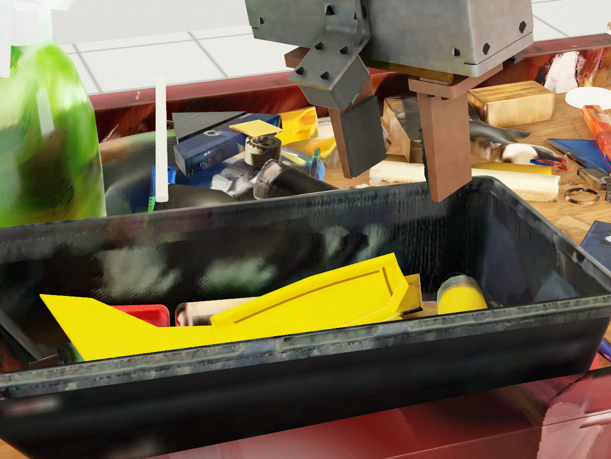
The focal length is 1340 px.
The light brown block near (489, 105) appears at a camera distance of 101 centimeters.
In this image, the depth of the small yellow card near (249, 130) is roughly 89 centimeters.
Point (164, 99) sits 97 centimeters from the camera.
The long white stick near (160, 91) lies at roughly 99 centimeters from the camera.
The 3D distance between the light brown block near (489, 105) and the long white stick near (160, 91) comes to 25 centimeters.
